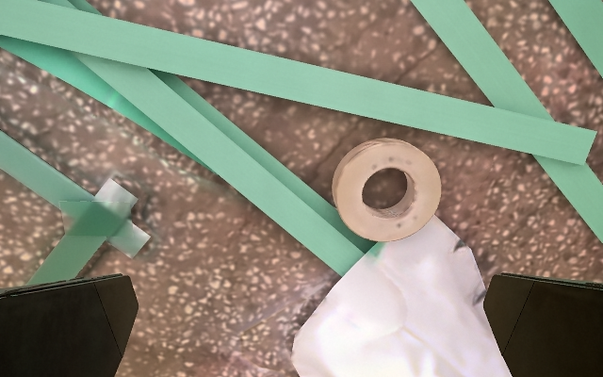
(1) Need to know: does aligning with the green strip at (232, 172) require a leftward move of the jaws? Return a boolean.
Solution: True
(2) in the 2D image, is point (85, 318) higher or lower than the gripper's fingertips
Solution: Lower
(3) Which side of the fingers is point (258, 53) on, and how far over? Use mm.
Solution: left 19
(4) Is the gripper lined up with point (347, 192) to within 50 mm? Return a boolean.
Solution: True
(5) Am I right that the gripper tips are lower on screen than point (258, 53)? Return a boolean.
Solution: True
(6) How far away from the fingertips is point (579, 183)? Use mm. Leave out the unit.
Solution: 158
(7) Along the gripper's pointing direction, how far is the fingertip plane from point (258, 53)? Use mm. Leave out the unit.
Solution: 101
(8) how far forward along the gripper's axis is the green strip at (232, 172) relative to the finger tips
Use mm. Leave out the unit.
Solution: 87
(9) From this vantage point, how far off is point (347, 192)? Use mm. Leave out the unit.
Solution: 196
